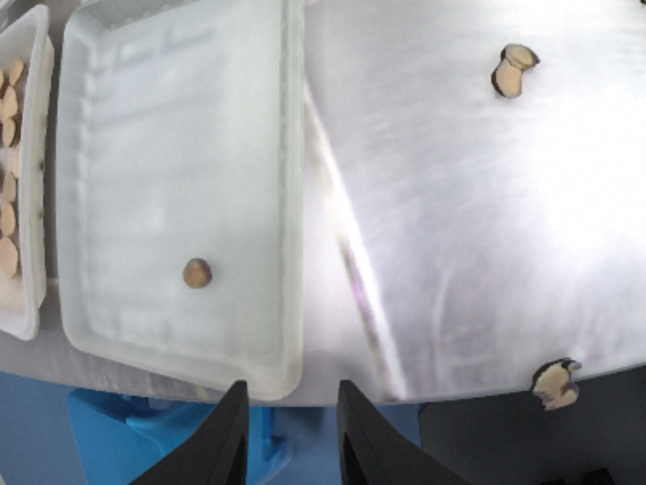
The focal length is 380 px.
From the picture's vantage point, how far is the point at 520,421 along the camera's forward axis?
0.575 meters

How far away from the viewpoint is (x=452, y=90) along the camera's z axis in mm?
121

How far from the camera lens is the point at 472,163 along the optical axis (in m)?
0.121

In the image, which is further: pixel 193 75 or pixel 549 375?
pixel 193 75

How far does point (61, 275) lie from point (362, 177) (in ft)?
0.505

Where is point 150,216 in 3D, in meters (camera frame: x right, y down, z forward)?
(-0.076, -0.012, 0.158)

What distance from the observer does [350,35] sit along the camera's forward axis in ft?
0.425

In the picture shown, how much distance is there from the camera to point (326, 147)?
0.135 meters

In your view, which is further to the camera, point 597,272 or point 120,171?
point 120,171

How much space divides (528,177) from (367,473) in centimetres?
10.2

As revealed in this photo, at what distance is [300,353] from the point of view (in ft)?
0.415

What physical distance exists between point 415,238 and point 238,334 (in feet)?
0.257

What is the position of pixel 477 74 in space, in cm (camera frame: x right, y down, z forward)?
(5.4, -5.8, 11.8)

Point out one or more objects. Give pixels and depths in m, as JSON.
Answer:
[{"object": "stray slice", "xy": [552, 393], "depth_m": 0.114}, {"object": "white plastic tray", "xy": [193, 166], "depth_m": 0.150}]

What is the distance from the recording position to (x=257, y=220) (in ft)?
0.469

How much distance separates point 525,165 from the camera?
0.116m
